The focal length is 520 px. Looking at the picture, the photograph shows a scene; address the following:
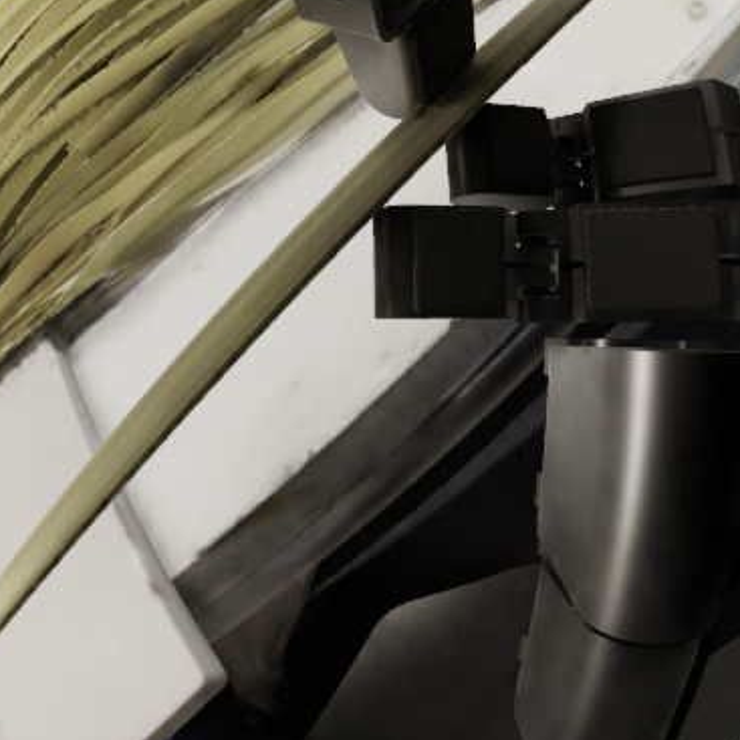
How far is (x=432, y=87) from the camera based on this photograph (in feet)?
0.31

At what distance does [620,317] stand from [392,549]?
0.94 m

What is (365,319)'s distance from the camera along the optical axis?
200 mm

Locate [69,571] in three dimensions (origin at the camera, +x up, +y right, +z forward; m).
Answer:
(-0.100, -0.142, 0.208)

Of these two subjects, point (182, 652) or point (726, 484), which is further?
point (182, 652)

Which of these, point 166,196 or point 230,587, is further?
point 166,196

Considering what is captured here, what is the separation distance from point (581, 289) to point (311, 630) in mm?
1044

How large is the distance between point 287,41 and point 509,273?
25.5 cm

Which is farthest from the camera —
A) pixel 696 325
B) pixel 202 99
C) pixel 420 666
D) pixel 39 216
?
pixel 696 325

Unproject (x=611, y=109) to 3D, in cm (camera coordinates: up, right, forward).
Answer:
(5.9, 5.7, 10.1)

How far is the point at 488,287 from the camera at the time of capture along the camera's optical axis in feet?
0.32

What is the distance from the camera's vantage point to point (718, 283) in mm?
85

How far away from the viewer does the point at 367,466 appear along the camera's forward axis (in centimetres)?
20.7

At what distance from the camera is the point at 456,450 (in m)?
0.80

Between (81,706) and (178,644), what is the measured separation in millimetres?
77

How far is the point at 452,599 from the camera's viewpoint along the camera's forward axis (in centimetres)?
48.8

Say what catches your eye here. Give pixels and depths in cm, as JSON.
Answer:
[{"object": "palm leaf strips", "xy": [53, 251], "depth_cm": 29.5}, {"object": "olive-yellow strip", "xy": [77, 182], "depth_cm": 32.6}, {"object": "long yellow strip", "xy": [349, 194], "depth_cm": 9.9}]

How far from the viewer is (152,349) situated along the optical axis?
0.855 feet
